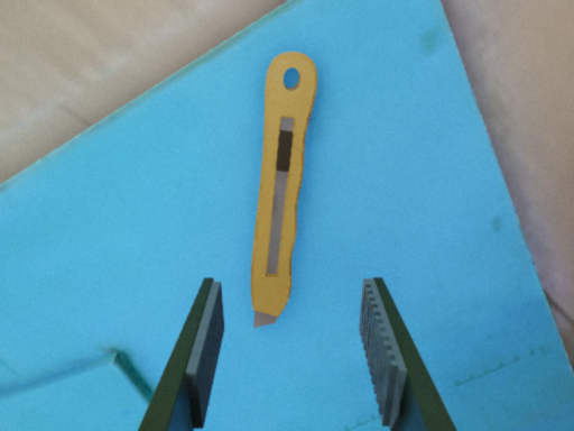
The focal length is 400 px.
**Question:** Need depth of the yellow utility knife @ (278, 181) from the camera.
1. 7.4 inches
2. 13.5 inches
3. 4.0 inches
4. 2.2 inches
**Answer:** 1.

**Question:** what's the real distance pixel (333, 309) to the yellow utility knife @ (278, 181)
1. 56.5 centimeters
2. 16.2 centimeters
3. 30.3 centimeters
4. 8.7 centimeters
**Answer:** 4.

